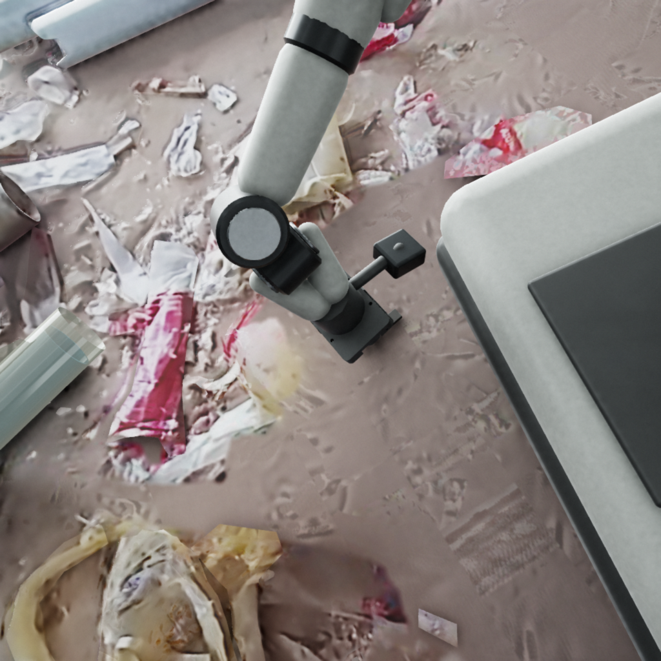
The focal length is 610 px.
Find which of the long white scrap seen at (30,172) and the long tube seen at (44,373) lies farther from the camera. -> long white scrap
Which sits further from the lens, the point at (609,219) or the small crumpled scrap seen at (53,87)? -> small crumpled scrap seen at (53,87)
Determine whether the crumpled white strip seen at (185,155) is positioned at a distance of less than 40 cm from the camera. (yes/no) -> No.
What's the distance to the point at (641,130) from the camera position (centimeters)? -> 54.6
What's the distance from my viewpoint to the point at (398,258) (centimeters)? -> 63.7
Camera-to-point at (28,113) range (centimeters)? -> 106.6
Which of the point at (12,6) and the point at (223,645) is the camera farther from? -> point at (12,6)
